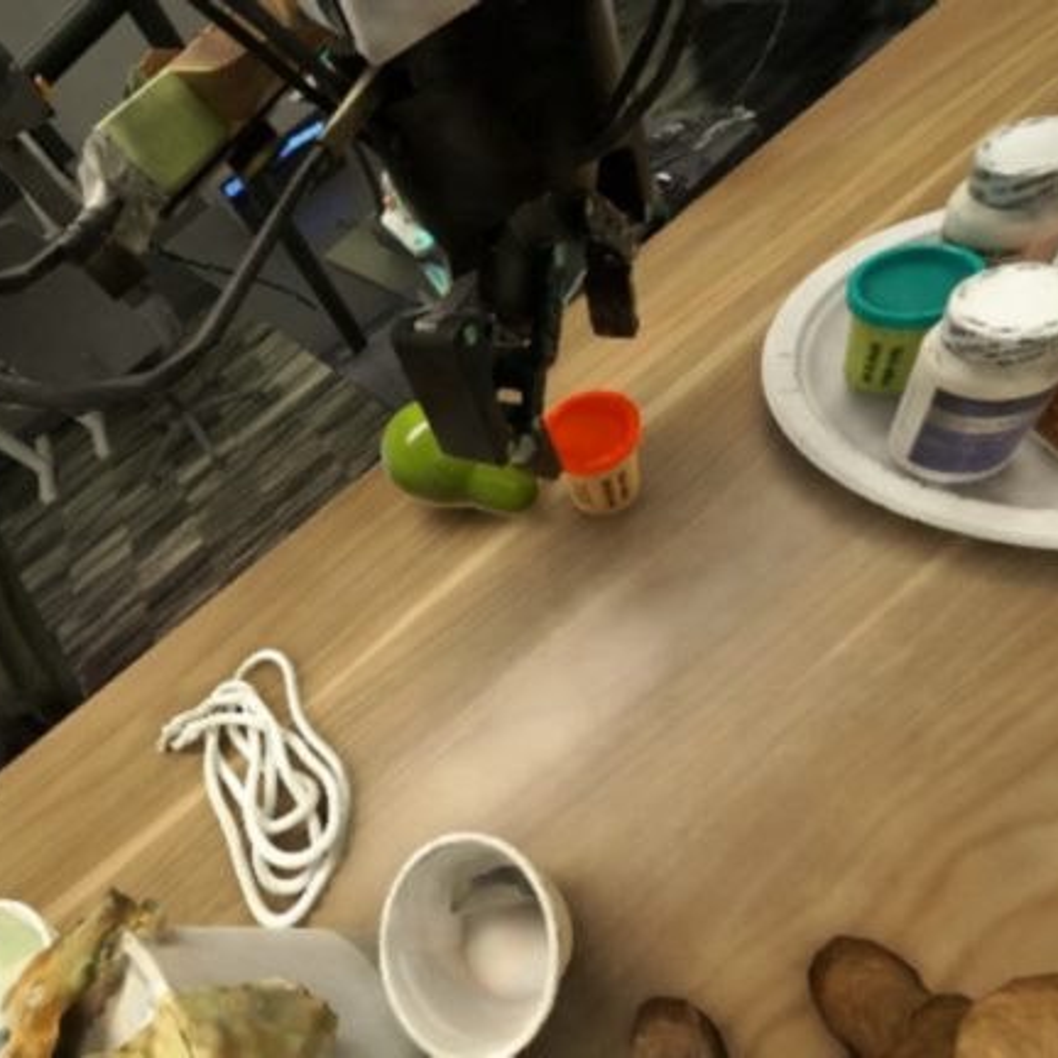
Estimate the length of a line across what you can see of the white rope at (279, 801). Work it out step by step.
True size ≈ 12.5 cm
Opposite edges: (213, 691), (326, 878)
Size in the image = √((326 − 213)² + (878 − 691)²) = 218 px
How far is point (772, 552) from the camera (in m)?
0.270
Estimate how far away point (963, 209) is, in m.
0.249
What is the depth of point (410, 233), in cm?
76.2
